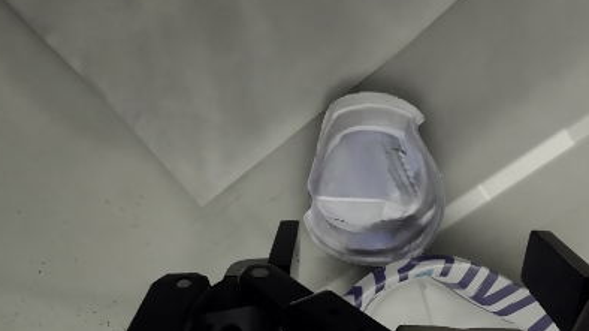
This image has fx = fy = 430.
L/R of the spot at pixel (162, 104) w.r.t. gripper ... left
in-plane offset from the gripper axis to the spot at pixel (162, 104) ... 120 mm to the left; 43 mm up
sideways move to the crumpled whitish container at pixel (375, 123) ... 8 mm to the left
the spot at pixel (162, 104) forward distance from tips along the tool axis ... 74 mm
